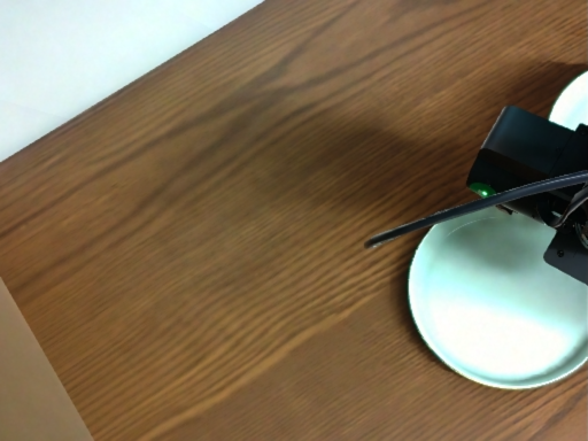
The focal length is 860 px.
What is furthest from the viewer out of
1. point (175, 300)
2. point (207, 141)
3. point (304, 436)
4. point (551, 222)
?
point (207, 141)

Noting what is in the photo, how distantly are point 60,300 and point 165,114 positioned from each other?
227 millimetres

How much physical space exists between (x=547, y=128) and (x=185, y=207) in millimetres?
441

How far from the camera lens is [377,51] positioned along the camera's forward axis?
3.076ft

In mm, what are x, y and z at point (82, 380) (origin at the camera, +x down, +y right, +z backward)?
(156, -206, -837)

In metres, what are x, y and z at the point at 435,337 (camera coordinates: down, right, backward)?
(0.110, 0.134, -0.812)

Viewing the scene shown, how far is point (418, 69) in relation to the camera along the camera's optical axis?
92.6 cm

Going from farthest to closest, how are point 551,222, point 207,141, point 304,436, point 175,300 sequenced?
point 207,141
point 175,300
point 304,436
point 551,222

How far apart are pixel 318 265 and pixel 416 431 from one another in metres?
0.184

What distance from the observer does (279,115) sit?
36.23 inches

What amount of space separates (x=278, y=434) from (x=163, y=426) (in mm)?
110

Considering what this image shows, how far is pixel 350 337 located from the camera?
83.0 cm

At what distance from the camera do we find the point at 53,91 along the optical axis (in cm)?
88.4

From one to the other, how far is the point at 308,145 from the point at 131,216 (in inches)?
7.81

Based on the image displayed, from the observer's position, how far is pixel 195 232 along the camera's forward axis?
0.881m

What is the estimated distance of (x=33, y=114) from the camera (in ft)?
2.937

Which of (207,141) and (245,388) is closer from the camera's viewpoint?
(245,388)

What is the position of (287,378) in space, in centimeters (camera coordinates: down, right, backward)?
(15.0, -0.6, -82.2)

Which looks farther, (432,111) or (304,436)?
(432,111)

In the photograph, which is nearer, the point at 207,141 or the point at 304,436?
the point at 304,436

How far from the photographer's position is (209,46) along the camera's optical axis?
0.957m

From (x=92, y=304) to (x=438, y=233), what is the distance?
1.150 feet

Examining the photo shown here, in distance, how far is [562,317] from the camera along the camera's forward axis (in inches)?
31.78
